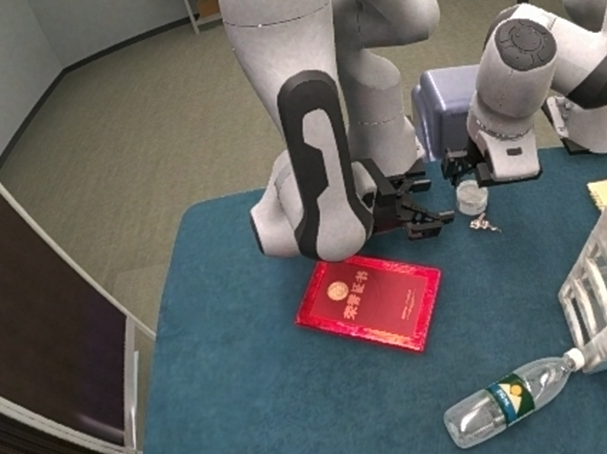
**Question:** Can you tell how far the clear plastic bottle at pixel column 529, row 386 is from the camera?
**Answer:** It's about 46 cm away.

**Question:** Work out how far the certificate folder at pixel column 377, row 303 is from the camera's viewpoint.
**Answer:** Roughly 66 cm.

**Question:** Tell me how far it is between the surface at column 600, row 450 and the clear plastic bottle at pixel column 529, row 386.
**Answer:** I'd say 17 cm.

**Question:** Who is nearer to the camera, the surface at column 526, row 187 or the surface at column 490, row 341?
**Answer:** The surface at column 490, row 341 is closer.

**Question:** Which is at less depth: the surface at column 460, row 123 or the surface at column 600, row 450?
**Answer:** Pretty sure it's the surface at column 600, row 450.

